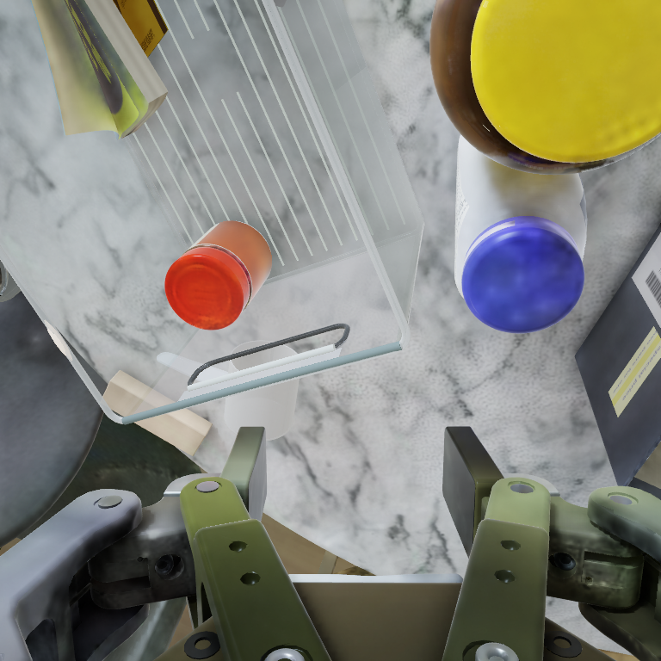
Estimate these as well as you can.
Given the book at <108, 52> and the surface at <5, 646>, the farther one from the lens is the book at <108, 52>.
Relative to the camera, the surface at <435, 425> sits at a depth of 0.405 m.
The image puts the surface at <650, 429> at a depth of 0.251 m.
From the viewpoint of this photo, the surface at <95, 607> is 0.123 m away.
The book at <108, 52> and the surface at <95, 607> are 0.178 m apart.
